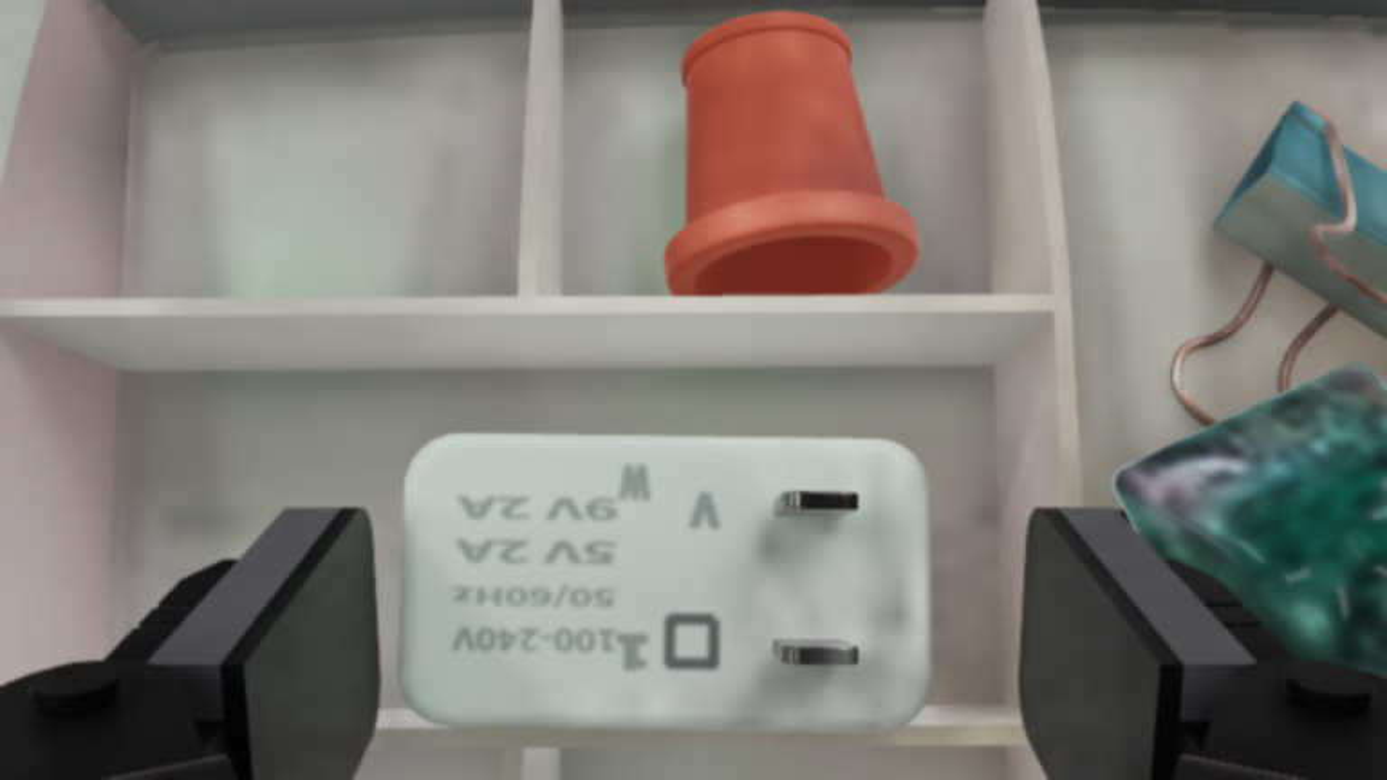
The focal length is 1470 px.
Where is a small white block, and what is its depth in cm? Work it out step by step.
Location: (793, 546)
Edges: (401, 579), (931, 586)
Apparent size = sqrt((931 - 401)^2 + (586 - 579)^2) = 530 px
Actual size ≈ 4.9 cm
Depth = focal length * actual size / apparent size = 1470 * 4.9 / 530 = 13.6 cm
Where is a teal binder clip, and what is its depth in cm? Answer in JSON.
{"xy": [1303, 188], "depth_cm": 17.7}
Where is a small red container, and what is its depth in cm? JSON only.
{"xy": [752, 127], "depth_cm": 16.8}
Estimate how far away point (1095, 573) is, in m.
0.113
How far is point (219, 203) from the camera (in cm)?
19.0
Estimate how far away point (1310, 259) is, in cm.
18.4
